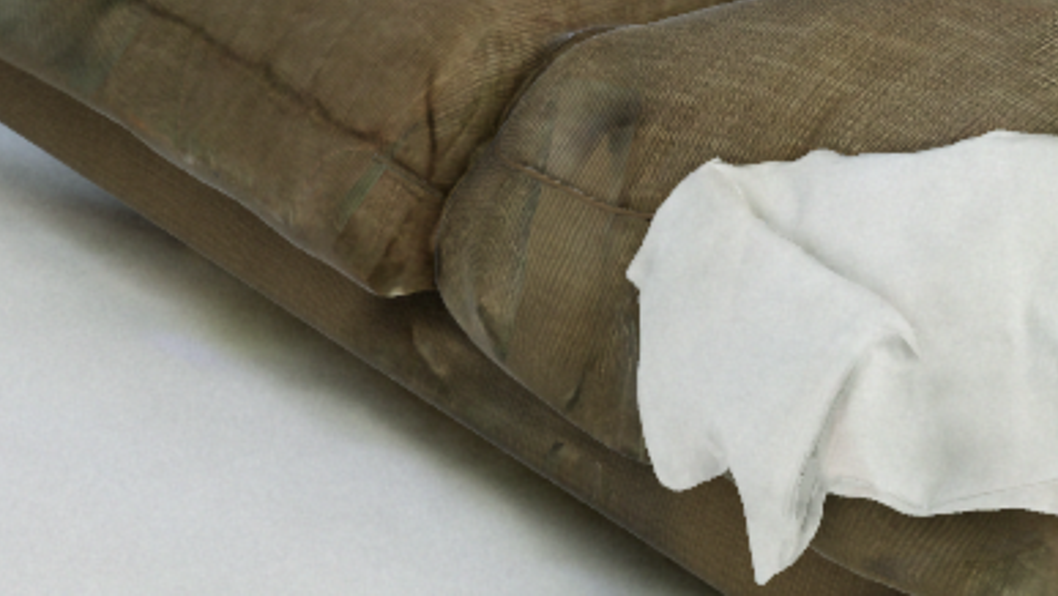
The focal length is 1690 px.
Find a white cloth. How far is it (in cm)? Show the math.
Location: (848, 291)
Opposite edges: (956, 143), (992, 508)
Span in the image = sqrt((992 - 956)^2 + (508 - 143)^2) = 367 px
Actual span: about 18.1 cm
Depth = focal length * actual span / span in the image = 1690 * 18.1 / 367 = 83.3 cm
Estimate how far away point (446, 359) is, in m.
1.059
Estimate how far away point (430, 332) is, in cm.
107.1
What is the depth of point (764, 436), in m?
0.783
